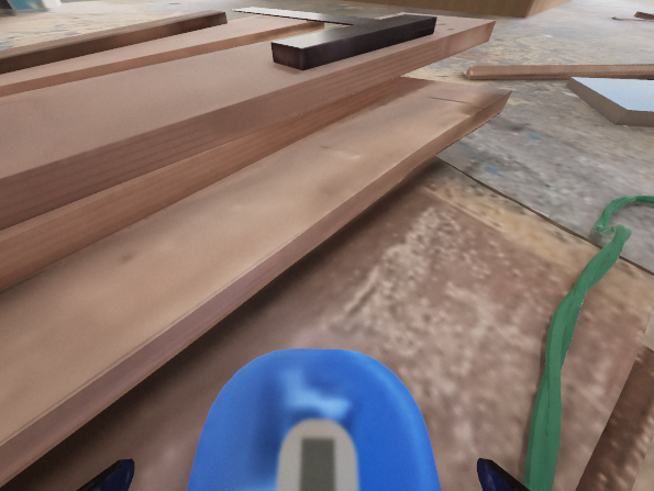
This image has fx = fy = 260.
Q: Which one's nearer, the brown wooden board @ 51,244 or the point at 251,82?
A: the brown wooden board @ 51,244
Q: Which one's nearer, the green cord @ 541,432 or the white square panel @ 609,95?
A: the green cord
Q: Which one's nearer, the brown wooden plank @ 150,123 or the thin brown batten @ 578,69?
A: the brown wooden plank
Q: Which one's nearer, the long brown board @ 134,279 or the dark grey try square @ 394,30?
A: the long brown board
Q: Which one's nearer, the point at 85,257 or the point at 147,32?
A: the point at 85,257
